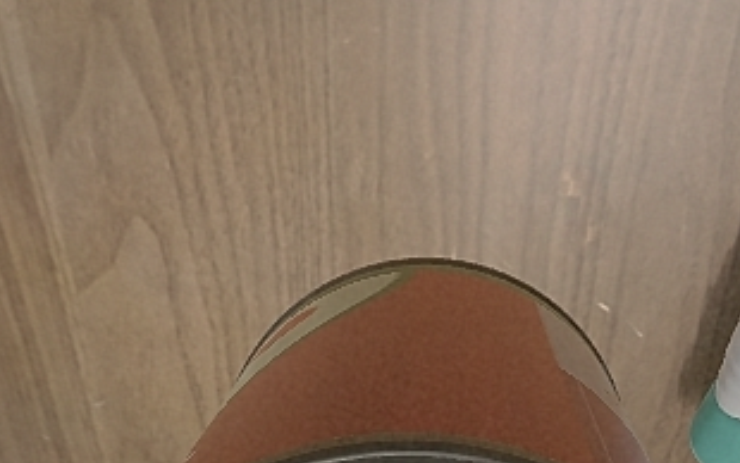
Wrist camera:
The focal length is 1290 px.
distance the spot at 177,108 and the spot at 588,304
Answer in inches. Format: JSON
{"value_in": 5.6}
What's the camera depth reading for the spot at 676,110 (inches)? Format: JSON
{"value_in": 13.6}
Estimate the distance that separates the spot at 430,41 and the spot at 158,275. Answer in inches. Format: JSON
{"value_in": 4.8}
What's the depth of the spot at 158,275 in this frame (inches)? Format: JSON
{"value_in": 15.8}
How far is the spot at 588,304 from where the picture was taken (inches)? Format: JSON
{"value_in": 16.0}
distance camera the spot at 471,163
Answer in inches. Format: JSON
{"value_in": 14.3}
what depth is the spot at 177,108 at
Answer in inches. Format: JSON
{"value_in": 13.9}
